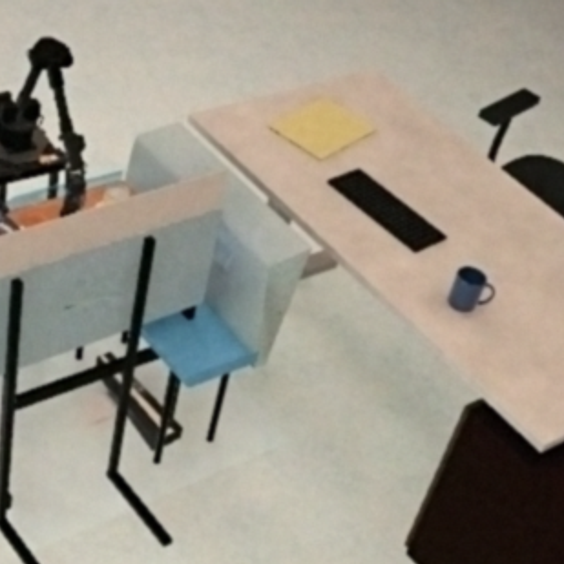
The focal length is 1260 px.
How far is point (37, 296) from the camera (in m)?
2.955
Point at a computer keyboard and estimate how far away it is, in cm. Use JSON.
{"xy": [365, 194], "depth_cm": 356.5}
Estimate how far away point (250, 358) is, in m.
3.417
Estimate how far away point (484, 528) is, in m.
3.324
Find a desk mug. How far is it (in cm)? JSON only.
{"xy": [468, 276], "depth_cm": 329.5}
